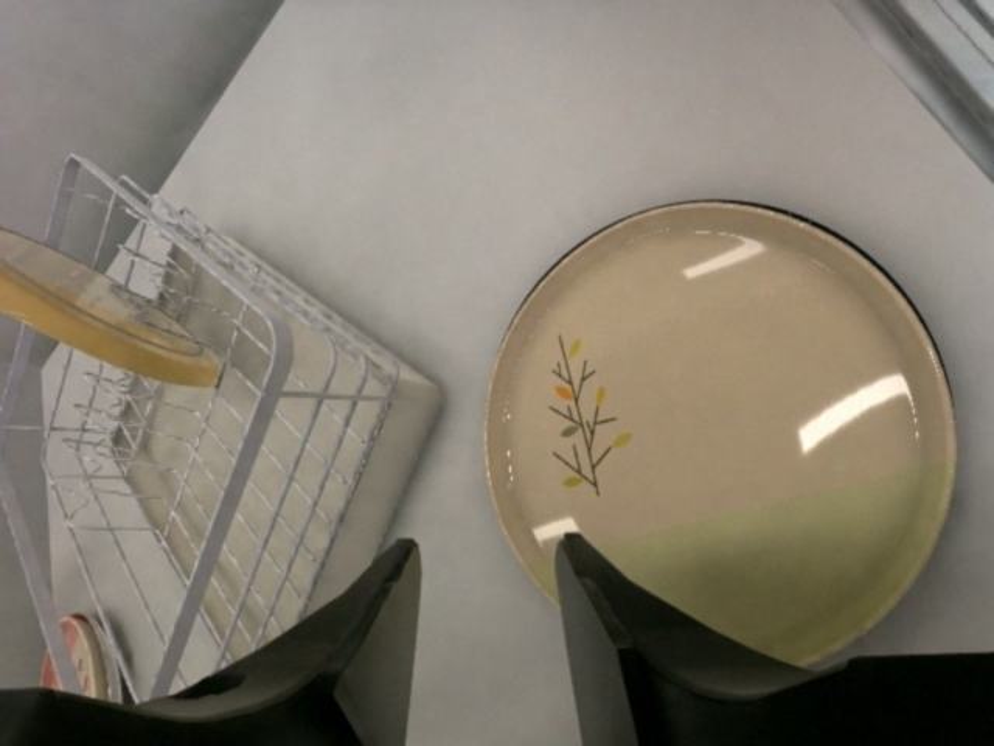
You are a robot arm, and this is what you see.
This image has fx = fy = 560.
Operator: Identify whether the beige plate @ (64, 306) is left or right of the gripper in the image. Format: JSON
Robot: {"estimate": "left"}
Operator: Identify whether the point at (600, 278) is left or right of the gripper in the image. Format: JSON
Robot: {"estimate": "right"}
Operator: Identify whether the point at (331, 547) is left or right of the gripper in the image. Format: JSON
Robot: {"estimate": "left"}
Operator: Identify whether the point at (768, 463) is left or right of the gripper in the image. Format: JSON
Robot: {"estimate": "right"}
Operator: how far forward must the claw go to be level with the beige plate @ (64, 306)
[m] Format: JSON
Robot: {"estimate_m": 0.230}
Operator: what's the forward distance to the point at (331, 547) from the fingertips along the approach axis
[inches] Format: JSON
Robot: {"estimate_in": 5.3}
